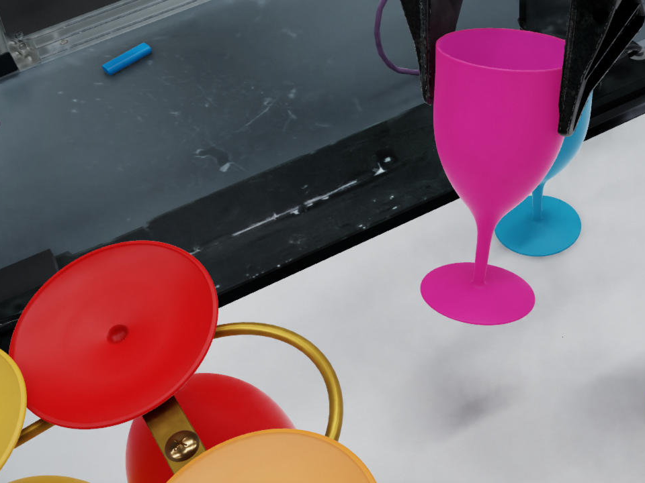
| the point at 234,45 camera range | 1.056 metres |
| the small blue bar at 142,51 vs the pink wine glass at 472,82 nearer | the pink wine glass |
| estimated depth of the gold wine glass rack at 277,331 | 0.294 metres |
| the point at 144,84 depth estimate | 1.029 metres |
| the point at 199,377 depth from viewpoint | 0.364 metres |
| line length the pink wine glass at 472,82 to the point at 199,377 | 0.218 metres |
| the point at 566,109 observed depth | 0.464 metres |
